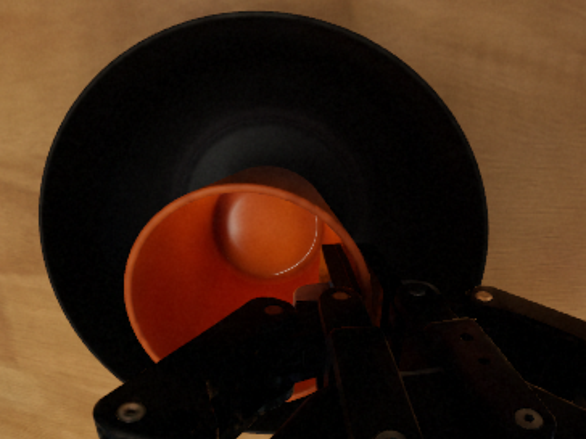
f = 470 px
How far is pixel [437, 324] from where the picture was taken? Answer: I'd estimate 0.102 meters.
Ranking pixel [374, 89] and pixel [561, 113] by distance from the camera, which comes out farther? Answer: Pixel [561, 113] sits farther back.
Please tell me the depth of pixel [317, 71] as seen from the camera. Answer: I'd estimate 0.185 meters.
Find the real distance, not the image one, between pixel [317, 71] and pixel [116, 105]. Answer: They're about 0.082 meters apart.
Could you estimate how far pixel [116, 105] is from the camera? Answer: Around 0.174 meters.
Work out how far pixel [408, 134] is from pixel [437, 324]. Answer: ~0.104 meters
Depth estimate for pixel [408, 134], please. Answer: Looks like 0.187 meters.
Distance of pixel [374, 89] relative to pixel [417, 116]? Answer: Roughly 0.021 meters in a straight line.
